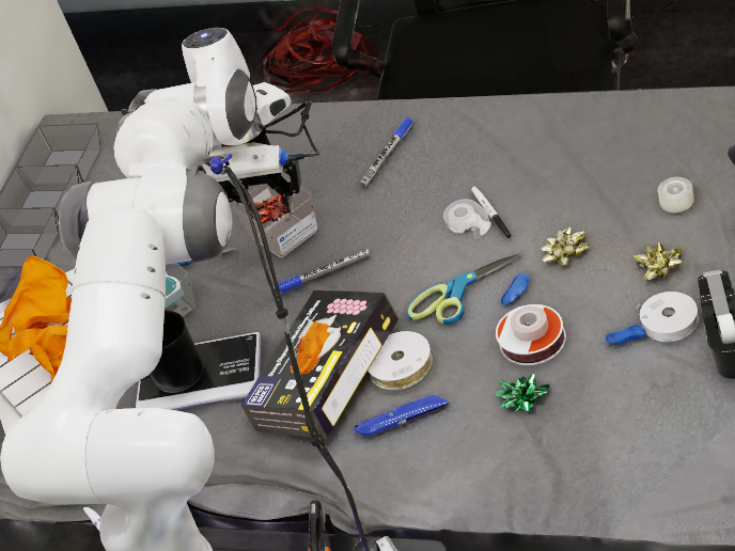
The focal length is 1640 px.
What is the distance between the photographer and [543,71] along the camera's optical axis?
327.8 cm

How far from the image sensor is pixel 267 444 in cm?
239.2

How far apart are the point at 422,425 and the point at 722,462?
433 mm

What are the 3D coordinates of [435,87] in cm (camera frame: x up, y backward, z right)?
(38.3, -334.1, 13.8)

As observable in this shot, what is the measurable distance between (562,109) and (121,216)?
105.9cm

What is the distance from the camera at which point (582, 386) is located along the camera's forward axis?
2.322m

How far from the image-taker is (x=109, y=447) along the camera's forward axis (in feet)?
6.040

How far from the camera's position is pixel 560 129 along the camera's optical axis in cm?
273.2

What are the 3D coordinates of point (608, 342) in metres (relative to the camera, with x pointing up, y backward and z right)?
(-0.096, -2.356, 0.347)

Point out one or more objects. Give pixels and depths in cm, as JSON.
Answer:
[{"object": "black tape dispenser", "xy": [725, 298], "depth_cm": 229.7}, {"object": "clear compartment organizer", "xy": [22, 220], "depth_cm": 287.2}]

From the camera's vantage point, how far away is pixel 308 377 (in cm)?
237.1

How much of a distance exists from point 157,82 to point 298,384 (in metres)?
2.514

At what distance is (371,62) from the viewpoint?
3415 mm

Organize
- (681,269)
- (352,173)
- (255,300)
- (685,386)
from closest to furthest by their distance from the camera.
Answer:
(685,386)
(681,269)
(255,300)
(352,173)

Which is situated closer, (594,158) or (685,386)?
(685,386)

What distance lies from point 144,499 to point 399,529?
18.96 inches

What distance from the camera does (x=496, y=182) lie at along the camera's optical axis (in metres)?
2.681

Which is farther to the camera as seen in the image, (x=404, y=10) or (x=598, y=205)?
(x=404, y=10)
